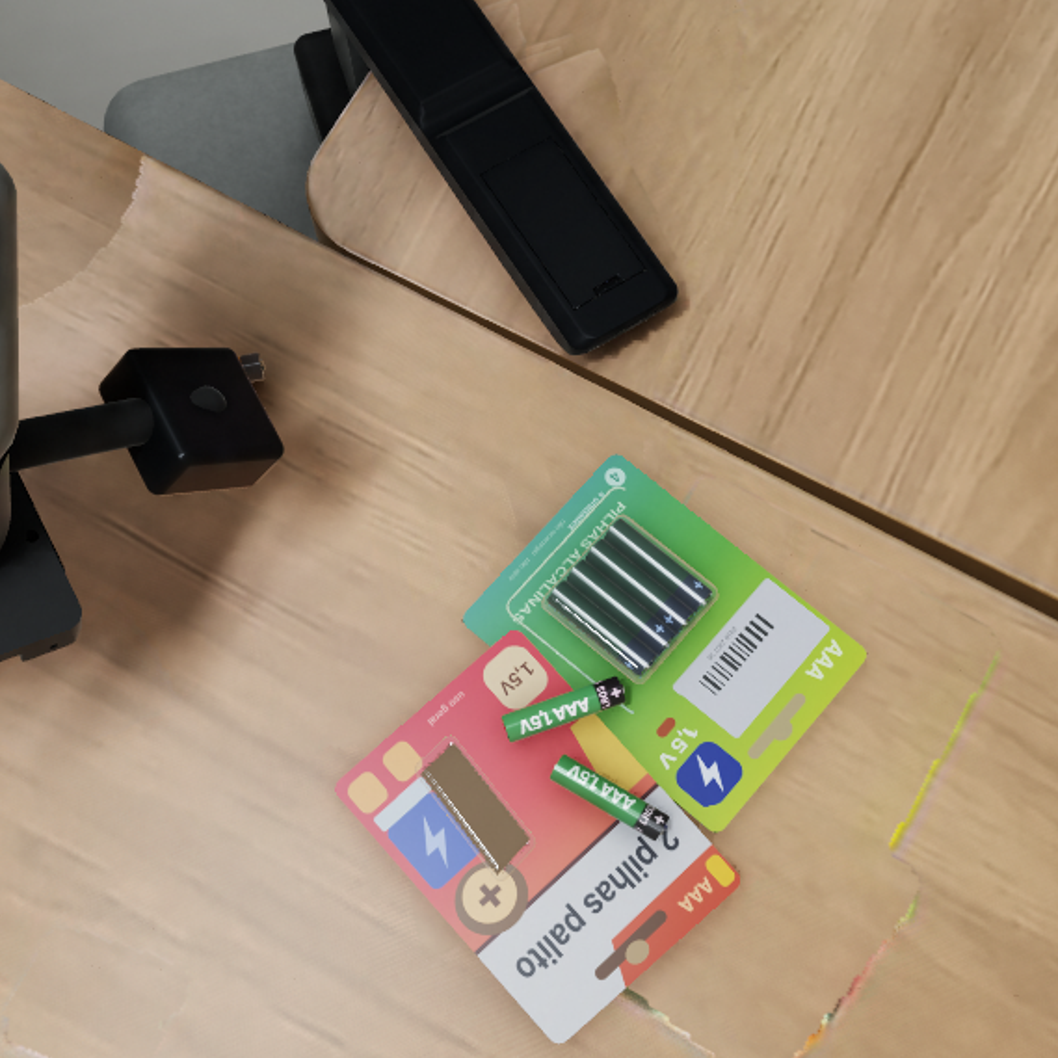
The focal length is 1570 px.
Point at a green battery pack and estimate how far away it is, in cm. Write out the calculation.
Pixel: (668, 595)
Edges: (539, 532), (793, 744)
Size in pixels = √((793 − 539)² + (744 − 532)²) = 331 px
True size ≈ 12.2 cm
Distance = focal length × true size ÷ size in pixels = 1570 × 12.2 ÷ 331 = 57.9 cm
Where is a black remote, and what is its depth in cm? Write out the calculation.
Pixel: (441, 34)
Edges: (433, 162), (537, 89)
Size in pixels = √((537 − 433)² + (162 − 89)²) = 127 px
True size ≈ 4.9 cm
Distance = focal length × true size ÷ size in pixels = 1570 × 4.9 ÷ 127 = 60.6 cm
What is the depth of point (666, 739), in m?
0.565
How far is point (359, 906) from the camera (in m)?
0.544
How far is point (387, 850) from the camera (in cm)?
54.5
